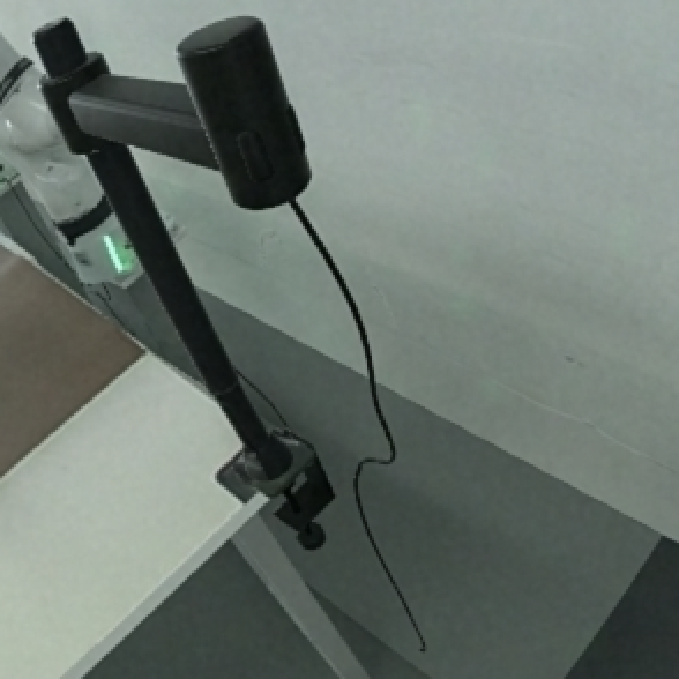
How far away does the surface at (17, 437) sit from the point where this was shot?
Approx. 90.3 cm.

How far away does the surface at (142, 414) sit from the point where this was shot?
Approx. 88.0 cm.

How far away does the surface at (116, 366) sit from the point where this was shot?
Approx. 95.6 cm.

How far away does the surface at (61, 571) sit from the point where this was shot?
Approx. 73.1 cm.

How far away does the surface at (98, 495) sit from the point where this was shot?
Approx. 80.0 cm.

